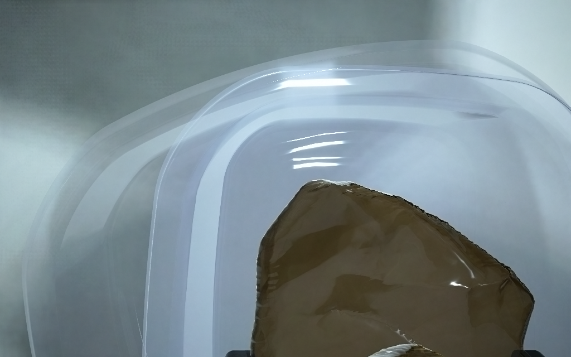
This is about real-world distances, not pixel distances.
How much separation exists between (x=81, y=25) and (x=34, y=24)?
0.015 metres

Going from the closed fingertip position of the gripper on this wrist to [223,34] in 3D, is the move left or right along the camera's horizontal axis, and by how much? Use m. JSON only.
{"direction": "left", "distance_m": 0.044}

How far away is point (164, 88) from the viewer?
0.697 ft

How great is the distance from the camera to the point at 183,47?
21.1 centimetres

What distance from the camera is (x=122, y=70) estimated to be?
0.691 feet

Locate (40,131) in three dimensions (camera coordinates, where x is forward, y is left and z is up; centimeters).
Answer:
(21.2, 8.1, 1.5)

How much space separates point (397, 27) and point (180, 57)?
73 millimetres

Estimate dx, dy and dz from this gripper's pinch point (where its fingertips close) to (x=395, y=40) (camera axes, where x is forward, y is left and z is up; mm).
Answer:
(54, -14, 96)

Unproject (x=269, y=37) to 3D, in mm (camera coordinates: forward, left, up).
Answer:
(212, 5, 47)

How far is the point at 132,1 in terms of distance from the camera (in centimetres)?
20.8

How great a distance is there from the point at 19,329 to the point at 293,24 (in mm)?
140

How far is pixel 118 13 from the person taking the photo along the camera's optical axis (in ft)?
0.682

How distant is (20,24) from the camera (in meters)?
0.207

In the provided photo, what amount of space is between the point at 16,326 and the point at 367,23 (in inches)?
6.23

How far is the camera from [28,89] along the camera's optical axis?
8.26 inches

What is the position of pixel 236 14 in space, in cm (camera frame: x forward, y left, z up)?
(21.0, 1.6, 5.4)

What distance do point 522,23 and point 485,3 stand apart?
0.014 metres

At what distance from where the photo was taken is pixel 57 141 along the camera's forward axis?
21.3 cm

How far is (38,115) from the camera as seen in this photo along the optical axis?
8.31 inches

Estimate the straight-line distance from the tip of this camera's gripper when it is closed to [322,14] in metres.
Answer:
0.117

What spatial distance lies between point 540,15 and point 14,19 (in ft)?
0.571
